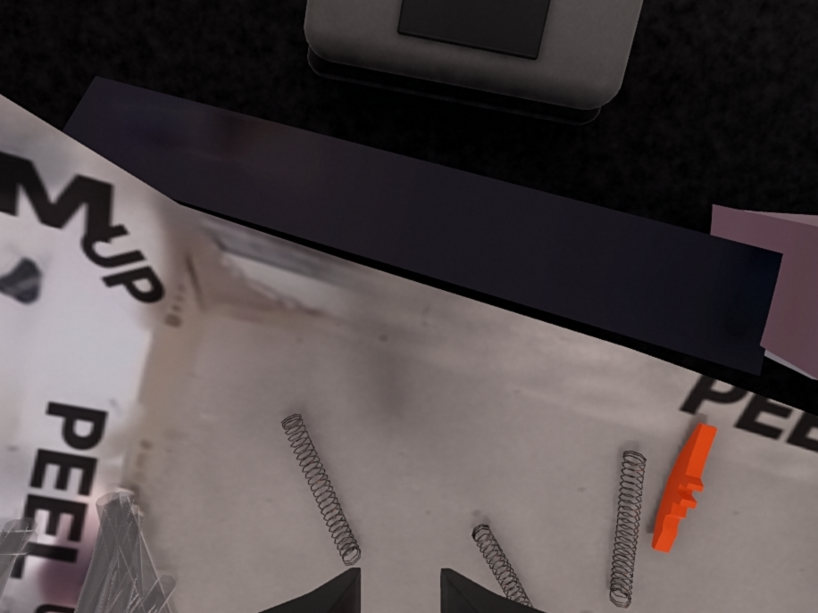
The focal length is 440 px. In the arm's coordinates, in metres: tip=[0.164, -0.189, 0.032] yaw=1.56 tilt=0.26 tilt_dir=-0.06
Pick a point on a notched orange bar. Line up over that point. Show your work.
Notched orange bar: at (689, 455)
Going straight down, the gripper lands at: (400, 484)
Error right in the picture ≈ 0.098 m
Error up in the picture ≈ 0.015 m
Picture right, in the arm's axes = (cos(yaw), sin(yaw)) = (cos(1.56), sin(1.56)) = (0.011, 1.000)
Picture up, in the arm's axes = (-sin(yaw), cos(yaw)) = (-1.000, 0.011)
Move = error right × picture right + error up × picture up = 0.098 × (0.011, 1.000) + 0.015 × (-1.000, 0.011) = (-0.014, 0.098) m
Target = tip + move = (0.164, -0.189) + (-0.014, 0.098) = (0.150, -0.091) m
Length of the move = √((-0.014)² + 0.098²) = 0.099 m
Lined up to begin with (within 0.02 m)? 0.099 ≥ 0.02, so no
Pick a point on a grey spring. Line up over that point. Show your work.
Grey spring: at (613, 590)
Going straight down, the gripper lands at: (400, 484)
Error right in the picture ≈ 0.079 m
Error up in the picture ≈ -0.042 m
Picture right, in the arm's axes = (cos(yaw), sin(yaw)) = (cos(1.56), sin(1.56)) = (0.011, 1.000)
Picture up, in the arm's axes = (-sin(yaw), cos(yaw)) = (-1.000, 0.011)
Move = error right × picture right + error up × picture up = 0.079 × (0.011, 1.000) + (-0.042) × (-1.000, 0.011) = (0.043, 0.079) m
Target = tip + move = (0.164, -0.189) + (0.043, 0.079) = (0.207, -0.110) m
Length of the move = √(0.043² + 0.079²) = 0.090 m
Lined up to begin with (within 0.02 m)? 0.090 ≥ 0.02, so no
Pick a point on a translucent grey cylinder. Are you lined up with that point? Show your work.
Translucent grey cylinder: at (132, 608)
Going straight down, the gripper lands at: (400, 484)
Error right in the picture ≈ -0.091 m
Error up in the picture ≈ -0.036 m
Picture right, in the arm's axes = (cos(yaw), sin(yaw)) = (cos(1.56), sin(1.56)) = (0.011, 1.000)
Picture up, in the arm's axes = (-sin(yaw), cos(yaw)) = (-1.000, 0.011)
Move = error right × picture right + error up × picture up = -0.091 × (0.011, 1.000) + (-0.036) × (-1.000, 0.011) = (0.035, -0.091) m
Target = tip + move = (0.164, -0.189) + (0.035, -0.091) = (0.199, -0.280) m
Length of the move = √(0.035² + (-0.091)²) = 0.097 m
Lined up (within 0.02 m)? 0.097 ≥ 0.02, so no
